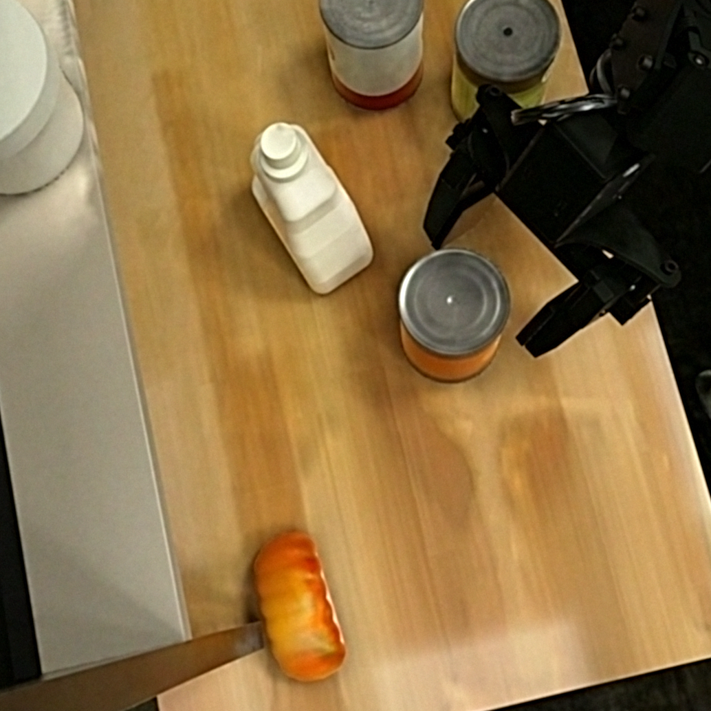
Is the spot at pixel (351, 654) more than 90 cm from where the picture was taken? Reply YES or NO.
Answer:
NO
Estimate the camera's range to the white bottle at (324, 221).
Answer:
The camera is separated from the white bottle at (324, 221) by 40.4 cm.
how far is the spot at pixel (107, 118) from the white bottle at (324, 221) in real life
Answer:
As the crow flies, the white bottle at (324, 221) to the spot at pixel (107, 118) is 14.4 cm.
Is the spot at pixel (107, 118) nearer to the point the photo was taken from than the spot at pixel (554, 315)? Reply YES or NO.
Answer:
NO
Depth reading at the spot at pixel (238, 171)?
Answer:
From the look of it, the spot at pixel (238, 171) is 47.2 cm from the camera.
